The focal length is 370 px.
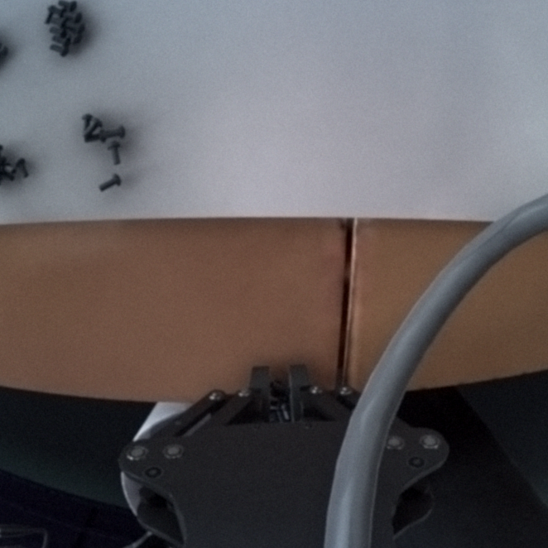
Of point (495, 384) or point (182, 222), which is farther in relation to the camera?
point (495, 384)

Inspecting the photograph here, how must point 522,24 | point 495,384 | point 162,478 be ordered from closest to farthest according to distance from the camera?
point 162,478
point 522,24
point 495,384

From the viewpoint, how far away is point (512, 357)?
163 millimetres

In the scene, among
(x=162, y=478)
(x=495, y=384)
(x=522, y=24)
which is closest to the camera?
(x=162, y=478)

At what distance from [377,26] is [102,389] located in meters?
0.206

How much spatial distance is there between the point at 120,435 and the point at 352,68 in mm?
1268

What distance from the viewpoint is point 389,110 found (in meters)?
0.132

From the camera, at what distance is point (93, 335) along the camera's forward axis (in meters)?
0.159

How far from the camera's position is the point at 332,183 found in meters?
0.139

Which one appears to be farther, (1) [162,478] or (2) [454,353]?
(2) [454,353]

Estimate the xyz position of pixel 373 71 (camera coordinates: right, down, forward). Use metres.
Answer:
(0.040, -0.079, 0.128)

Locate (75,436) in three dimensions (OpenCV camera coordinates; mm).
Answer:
(-691, 579, 1101)

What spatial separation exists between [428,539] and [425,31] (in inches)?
10.01

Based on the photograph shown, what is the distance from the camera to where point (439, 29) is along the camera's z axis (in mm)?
122

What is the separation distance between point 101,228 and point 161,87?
64mm

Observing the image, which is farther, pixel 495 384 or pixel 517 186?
pixel 495 384

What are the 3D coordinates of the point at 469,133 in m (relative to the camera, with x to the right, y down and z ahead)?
(0.082, -0.058, 0.133)

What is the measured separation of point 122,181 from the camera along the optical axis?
0.454 feet

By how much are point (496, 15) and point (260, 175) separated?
134 mm

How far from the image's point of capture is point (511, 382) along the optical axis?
1054 millimetres

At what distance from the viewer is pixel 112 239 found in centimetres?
14.8

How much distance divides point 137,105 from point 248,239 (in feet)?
0.233

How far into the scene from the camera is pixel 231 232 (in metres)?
0.147
